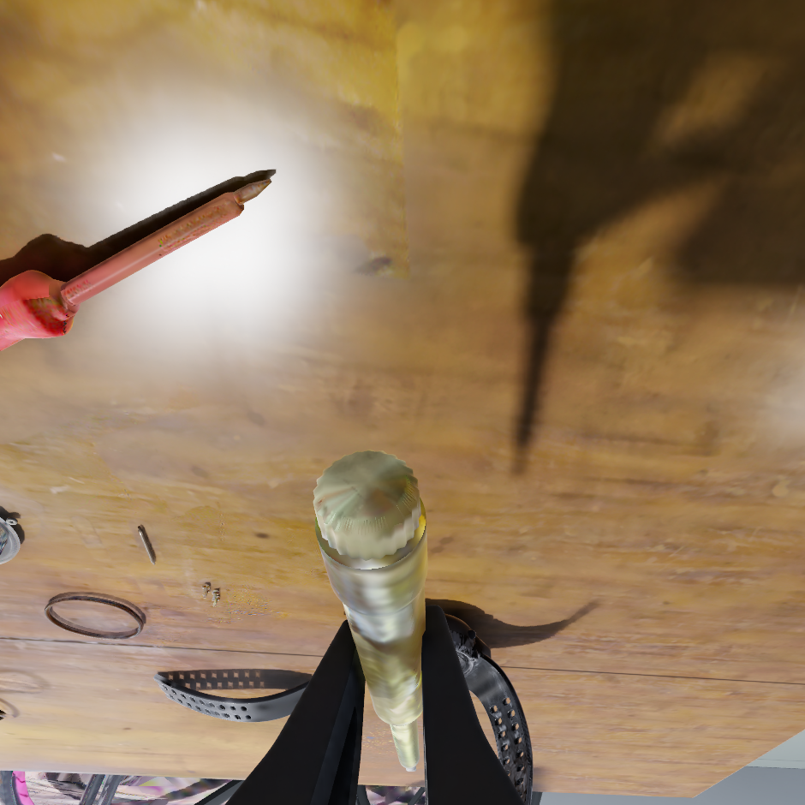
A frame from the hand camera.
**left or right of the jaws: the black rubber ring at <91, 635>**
Left, no doubt.

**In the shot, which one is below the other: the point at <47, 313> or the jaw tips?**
In the shot, the jaw tips are below the point at <47, 313>.

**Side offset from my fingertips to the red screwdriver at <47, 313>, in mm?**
82 millimeters left, roughly.

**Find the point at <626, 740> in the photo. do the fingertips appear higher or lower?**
In the photo, the fingertips appear higher than the point at <626, 740>.

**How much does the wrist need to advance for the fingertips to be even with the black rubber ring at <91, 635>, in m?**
It's 0.106 meters.

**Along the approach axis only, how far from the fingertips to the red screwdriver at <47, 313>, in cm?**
Roughly 5.7 centimeters ahead of the tips.

